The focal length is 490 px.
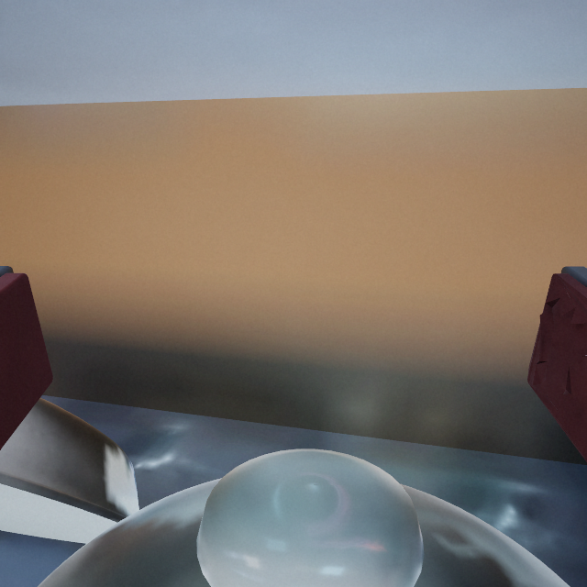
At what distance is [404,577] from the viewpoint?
0.070 m

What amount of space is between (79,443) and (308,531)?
12.0 cm

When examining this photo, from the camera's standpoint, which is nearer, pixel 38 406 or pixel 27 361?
pixel 27 361

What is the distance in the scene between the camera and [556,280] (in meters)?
0.078

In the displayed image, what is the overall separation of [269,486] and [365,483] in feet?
0.053

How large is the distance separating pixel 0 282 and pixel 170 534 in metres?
0.063

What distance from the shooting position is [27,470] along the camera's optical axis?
5.52 inches

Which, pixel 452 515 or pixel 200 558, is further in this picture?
pixel 452 515

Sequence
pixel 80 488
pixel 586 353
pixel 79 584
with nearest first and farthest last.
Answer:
1. pixel 586 353
2. pixel 79 584
3. pixel 80 488

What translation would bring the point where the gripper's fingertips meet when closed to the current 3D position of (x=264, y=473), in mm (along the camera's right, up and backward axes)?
(-4, -25, -1)

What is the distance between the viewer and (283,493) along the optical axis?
7.9 centimetres

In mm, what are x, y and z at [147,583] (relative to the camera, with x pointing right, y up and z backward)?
(-27, -54, -90)

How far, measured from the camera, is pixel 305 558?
2.67 inches

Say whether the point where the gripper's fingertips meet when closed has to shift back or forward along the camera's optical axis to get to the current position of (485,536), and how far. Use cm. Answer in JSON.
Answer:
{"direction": "forward", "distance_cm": 2.5}

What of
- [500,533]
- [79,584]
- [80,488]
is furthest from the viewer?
[80,488]

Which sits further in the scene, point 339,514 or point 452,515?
point 452,515

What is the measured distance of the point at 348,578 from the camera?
66 mm

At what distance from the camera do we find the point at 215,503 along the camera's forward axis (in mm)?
81

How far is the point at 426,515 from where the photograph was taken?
111 mm

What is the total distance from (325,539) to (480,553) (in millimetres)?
48

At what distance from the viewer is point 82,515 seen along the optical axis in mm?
260

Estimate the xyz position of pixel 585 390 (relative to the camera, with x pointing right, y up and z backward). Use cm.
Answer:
(4.2, -1.4, -7.0)

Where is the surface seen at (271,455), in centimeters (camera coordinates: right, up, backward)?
(-0.4, -3.1, -9.3)

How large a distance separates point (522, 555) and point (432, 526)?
0.070 feet

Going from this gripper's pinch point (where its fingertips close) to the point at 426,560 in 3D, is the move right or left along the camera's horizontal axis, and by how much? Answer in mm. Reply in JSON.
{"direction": "right", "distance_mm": 27}

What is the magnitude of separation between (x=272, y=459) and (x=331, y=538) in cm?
2.2

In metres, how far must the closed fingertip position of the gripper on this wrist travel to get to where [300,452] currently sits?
0.025
